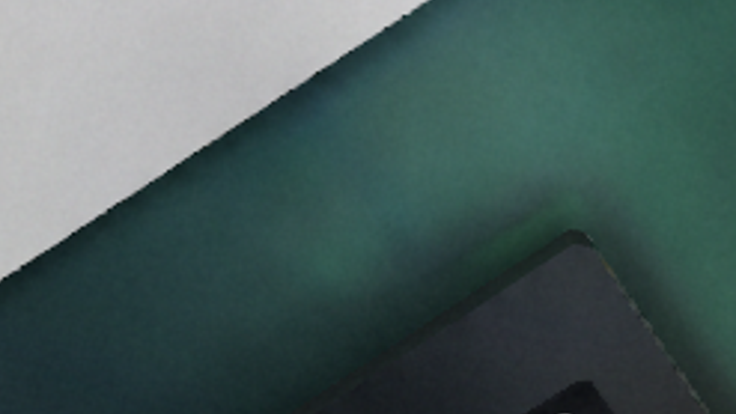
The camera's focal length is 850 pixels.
[INFO] the surface at (171, 239) camera depth (cm): 16
[INFO] distance from camera to the surface at (412, 344) (cm): 14
[INFO] est. distance the surface at (368, 120) to the surface at (585, 391) (cm): 6
